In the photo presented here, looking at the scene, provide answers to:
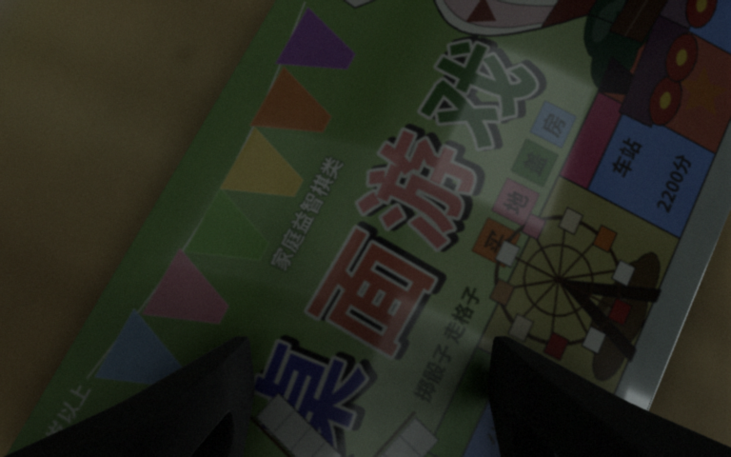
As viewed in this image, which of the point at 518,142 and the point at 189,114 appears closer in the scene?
the point at 518,142

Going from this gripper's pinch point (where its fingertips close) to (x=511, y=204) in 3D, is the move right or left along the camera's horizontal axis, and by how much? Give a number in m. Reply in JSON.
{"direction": "right", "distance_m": 0.031}

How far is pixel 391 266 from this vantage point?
0.096 m

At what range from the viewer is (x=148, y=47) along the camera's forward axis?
0.422ft

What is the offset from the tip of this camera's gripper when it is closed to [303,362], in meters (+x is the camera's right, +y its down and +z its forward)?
(-0.014, 0.001, 0.003)

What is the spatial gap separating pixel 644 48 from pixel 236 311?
4.36 inches

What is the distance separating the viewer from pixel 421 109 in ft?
0.327

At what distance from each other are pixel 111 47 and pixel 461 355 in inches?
5.06

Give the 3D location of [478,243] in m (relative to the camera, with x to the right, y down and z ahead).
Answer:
(0.025, 0.003, 0.096)

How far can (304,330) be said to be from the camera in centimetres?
9.5

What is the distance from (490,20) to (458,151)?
1.28 inches

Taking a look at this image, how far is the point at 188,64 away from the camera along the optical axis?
0.128 meters

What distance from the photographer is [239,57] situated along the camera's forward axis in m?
0.128

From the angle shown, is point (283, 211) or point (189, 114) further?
point (189, 114)

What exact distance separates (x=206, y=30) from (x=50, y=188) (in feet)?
0.205

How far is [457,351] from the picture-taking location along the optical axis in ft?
0.308

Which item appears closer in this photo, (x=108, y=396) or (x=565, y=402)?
(x=565, y=402)

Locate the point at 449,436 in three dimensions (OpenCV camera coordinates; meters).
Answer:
(0.018, 0.044, 0.092)

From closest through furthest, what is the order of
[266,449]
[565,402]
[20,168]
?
[565,402] → [266,449] → [20,168]

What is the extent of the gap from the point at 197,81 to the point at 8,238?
6.7 cm

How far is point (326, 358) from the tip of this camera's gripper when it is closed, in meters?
0.010

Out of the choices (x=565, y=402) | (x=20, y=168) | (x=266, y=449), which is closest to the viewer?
(x=565, y=402)

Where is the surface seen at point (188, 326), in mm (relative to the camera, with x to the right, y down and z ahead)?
(-38, 21, 95)

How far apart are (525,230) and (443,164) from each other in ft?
0.076

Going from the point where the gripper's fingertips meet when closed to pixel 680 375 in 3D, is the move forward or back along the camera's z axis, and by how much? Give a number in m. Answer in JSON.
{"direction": "forward", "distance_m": 0.026}

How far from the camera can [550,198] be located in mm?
97

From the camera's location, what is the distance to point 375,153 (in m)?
0.099
